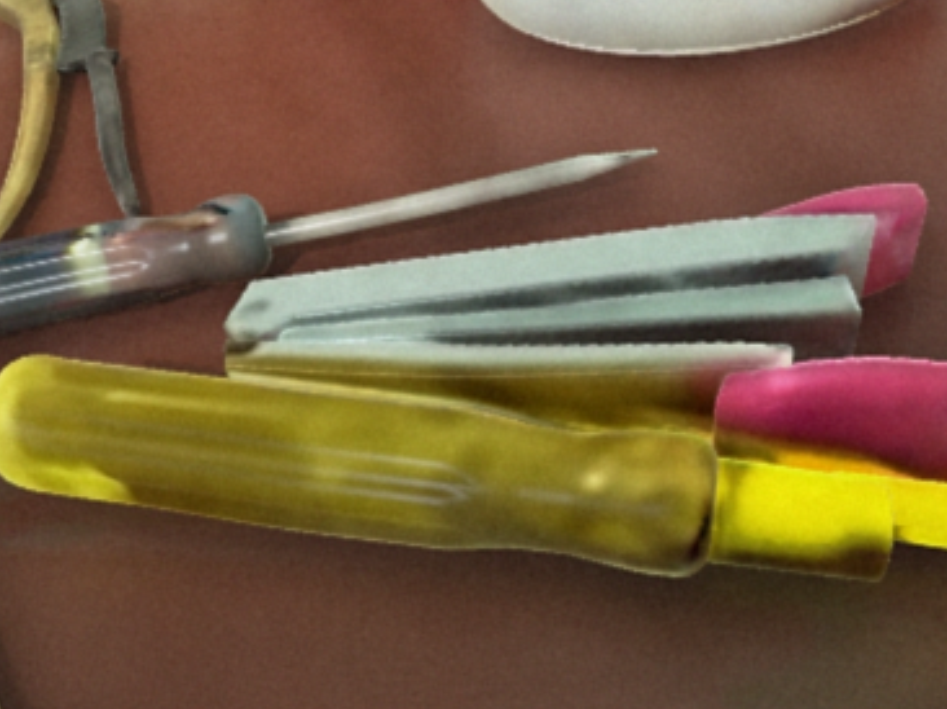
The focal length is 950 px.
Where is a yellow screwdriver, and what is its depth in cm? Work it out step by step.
Location: (371, 446)
Opposite edges: (576, 556), (592, 432)
Size in the image = √((592 − 576)² + (556 − 432)²) = 125 px
Actual size ≈ 1.5 cm
Depth = focal length × actual size / size in the image = 950 × 1.5 / 125 = 11.4 cm
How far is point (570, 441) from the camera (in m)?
0.113
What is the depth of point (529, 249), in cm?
13.7
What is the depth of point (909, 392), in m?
0.104
